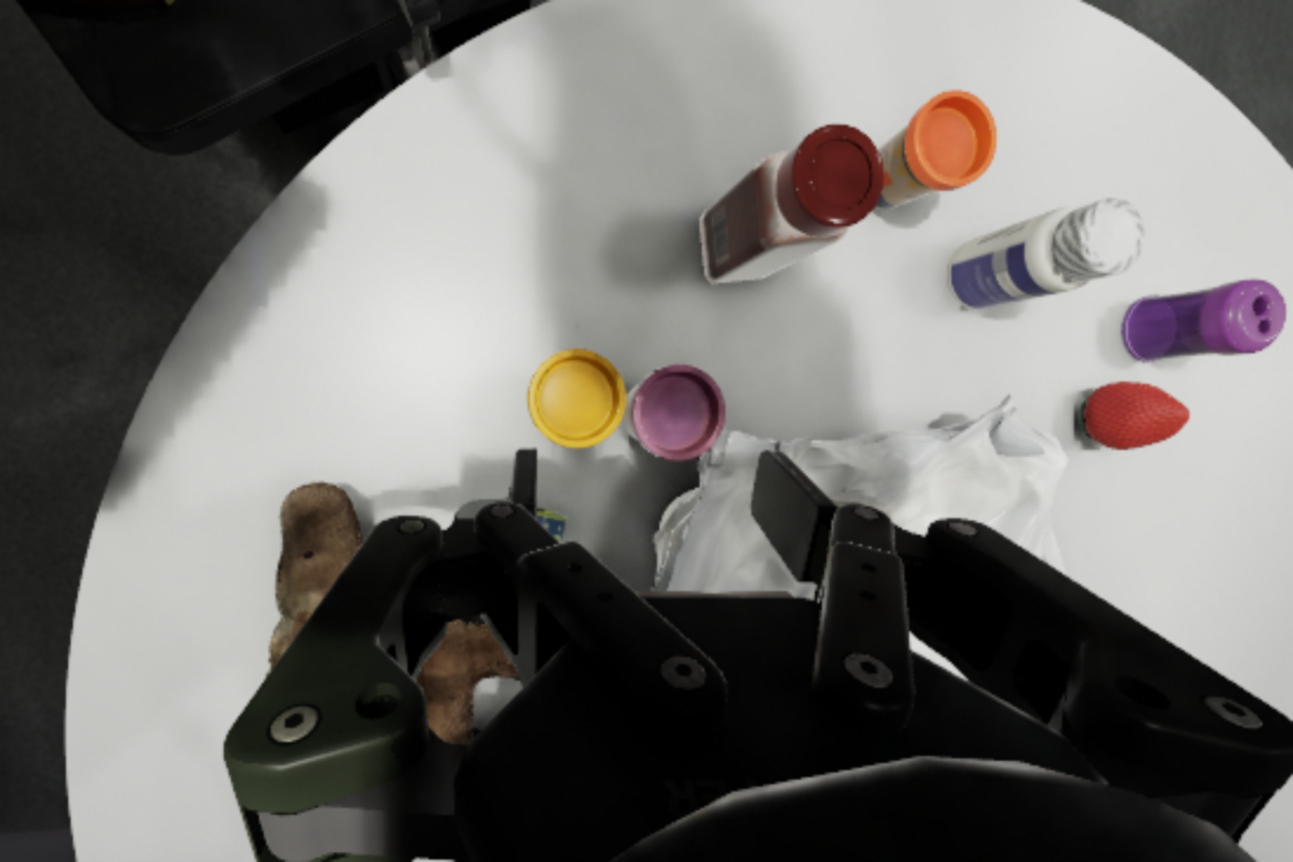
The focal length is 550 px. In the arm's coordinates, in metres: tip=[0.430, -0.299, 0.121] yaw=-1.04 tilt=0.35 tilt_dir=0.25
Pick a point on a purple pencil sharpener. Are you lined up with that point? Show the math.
Purple pencil sharpener: at (1176, 323)
Where the gripper would land: (583, 446)
Offset right in the image ≈ 0.393 m
Offset up in the image ≈ 0.083 m
Image right, in the arm's axes = (cos(yaw), sin(yaw)) = (cos(-1.04), sin(-1.04)) = (0.506, -0.862)
Image up, in the arm's axes = (-sin(yaw), cos(yaw)) = (0.862, 0.506)
Move = offset right · image right + offset up · image up = 0.393 · (0.506, -0.862) + 0.083 · (0.862, 0.506) = (0.270, -0.297) m
New position = tip + move = (0.430, -0.299) + (0.270, -0.297) = (0.700, -0.596) m
Length of the move = √(0.270² + (-0.297)²) = 0.401 m
Lined up (within 0.02 m)? 0.401 ≥ 0.02, so no
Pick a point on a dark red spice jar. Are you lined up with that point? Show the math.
Dark red spice jar: at (738, 248)
Where the gripper would land: (583, 446)
Offset right in the image ≈ 0.081 m
Offset up in the image ≈ 0.106 m
Image right, in the arm's axes = (cos(yaw), sin(yaw)) = (cos(-1.04), sin(-1.04)) = (0.506, -0.862)
Image up, in the arm's axes = (-sin(yaw), cos(yaw)) = (0.862, 0.506)
Move = offset right · image right + offset up · image up = 0.081 · (0.506, -0.862) + 0.106 · (0.862, 0.506) = (0.132, -0.016) m
New position = tip + move = (0.430, -0.299) + (0.132, -0.016) = (0.562, -0.315) m
Length of the move = √(0.132² + (-0.016)²) = 0.133 m
Lined up (within 0.02 m)? 0.133 ≥ 0.02, so no
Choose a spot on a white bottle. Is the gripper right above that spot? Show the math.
White bottle: at (1009, 260)
Where the gripper would land: (583, 446)
Offset right in the image ≈ 0.250 m
Offset up in the image ≈ 0.111 m
Image right, in the arm's axes = (cos(yaw), sin(yaw)) = (cos(-1.04), sin(-1.04)) = (0.506, -0.862)
Image up, in the arm's axes = (-sin(yaw), cos(yaw)) = (0.862, 0.506)
Move = offset right · image right + offset up · image up = 0.250 · (0.506, -0.862) + 0.111 · (0.862, 0.506) = (0.222, -0.159) m
New position = tip + move = (0.430, -0.299) + (0.222, -0.159) = (0.652, -0.458) m
Length of the move = √(0.222² + (-0.159)²) = 0.273 m
Lined up (within 0.02 m)? 0.273 ≥ 0.02, so no
